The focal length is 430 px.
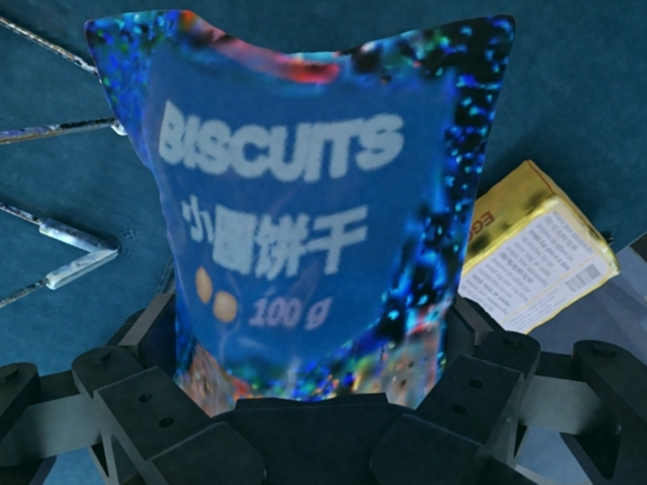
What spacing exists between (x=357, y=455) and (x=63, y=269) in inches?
12.68

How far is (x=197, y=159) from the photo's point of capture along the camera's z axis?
102 mm

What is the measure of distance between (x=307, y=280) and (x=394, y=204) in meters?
0.029

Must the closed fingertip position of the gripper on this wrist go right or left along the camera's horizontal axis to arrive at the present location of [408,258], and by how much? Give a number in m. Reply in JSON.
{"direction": "right", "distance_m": 0.029}

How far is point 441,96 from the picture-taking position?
10.4cm

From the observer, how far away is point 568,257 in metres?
0.313

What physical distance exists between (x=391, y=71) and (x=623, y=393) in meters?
0.084

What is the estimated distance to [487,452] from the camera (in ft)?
0.223

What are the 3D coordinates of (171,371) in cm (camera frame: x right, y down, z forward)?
(-4.7, 4.0, 13.0)

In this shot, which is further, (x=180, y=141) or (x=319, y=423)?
(x=180, y=141)

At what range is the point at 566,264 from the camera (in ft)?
1.042

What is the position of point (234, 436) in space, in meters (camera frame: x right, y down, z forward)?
(-0.013, 0.029, 0.064)

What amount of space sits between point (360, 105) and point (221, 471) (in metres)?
0.082

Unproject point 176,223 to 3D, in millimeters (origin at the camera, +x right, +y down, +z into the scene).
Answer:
(-41, -5, 117)

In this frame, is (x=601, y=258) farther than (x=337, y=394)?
Yes

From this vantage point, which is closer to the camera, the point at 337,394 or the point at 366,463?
the point at 366,463

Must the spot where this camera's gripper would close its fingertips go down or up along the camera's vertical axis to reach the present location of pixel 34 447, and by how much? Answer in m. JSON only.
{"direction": "down", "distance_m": 0.022}

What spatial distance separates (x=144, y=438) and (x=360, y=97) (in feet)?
0.276

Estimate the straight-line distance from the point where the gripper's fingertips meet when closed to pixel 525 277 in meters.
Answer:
0.230

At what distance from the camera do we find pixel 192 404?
7.5 centimetres

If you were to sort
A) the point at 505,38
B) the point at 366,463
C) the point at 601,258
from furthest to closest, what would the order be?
1. the point at 601,258
2. the point at 505,38
3. the point at 366,463

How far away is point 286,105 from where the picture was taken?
10.3 centimetres

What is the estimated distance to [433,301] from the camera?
0.399ft

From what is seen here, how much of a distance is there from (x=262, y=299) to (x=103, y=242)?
0.312 meters

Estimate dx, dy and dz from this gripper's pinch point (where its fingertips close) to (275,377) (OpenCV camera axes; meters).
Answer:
(-0.005, 0.010, -0.048)

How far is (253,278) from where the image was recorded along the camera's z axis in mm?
101

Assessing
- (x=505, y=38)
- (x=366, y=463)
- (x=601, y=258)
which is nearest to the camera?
(x=366, y=463)
